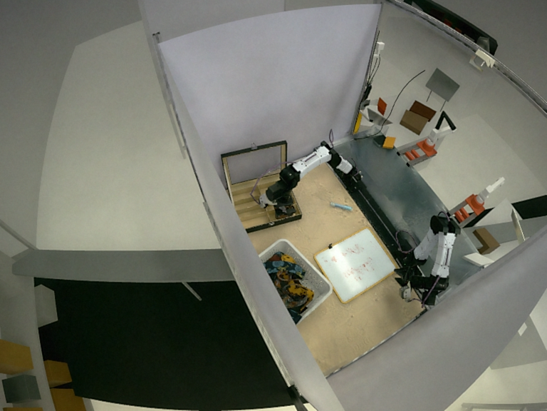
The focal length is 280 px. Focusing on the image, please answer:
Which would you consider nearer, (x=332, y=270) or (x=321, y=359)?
(x=321, y=359)

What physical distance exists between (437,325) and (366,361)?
333mm

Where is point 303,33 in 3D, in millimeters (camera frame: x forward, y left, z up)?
(1007, -124, 721)

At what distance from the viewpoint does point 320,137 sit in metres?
1.676

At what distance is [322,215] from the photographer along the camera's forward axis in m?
1.475

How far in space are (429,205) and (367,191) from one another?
0.414 meters

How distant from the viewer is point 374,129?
6.069 feet

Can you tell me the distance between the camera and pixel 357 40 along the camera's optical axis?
1.178m

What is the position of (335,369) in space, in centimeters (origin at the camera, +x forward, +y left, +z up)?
(104.9, -27.1, -72.2)

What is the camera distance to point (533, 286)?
1.263 ft

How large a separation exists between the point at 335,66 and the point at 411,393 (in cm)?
136.2

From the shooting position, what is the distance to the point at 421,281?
104.4cm

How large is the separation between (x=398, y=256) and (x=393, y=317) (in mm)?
325

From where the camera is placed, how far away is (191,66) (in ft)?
2.887

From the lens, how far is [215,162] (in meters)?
1.343

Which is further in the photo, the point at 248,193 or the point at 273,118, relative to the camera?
the point at 248,193

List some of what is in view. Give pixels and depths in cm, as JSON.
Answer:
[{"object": "dark blue patterned tie", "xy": [285, 267], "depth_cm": 120.2}, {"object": "whiteboard", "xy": [342, 264], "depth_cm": 131.8}]

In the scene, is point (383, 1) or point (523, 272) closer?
point (523, 272)
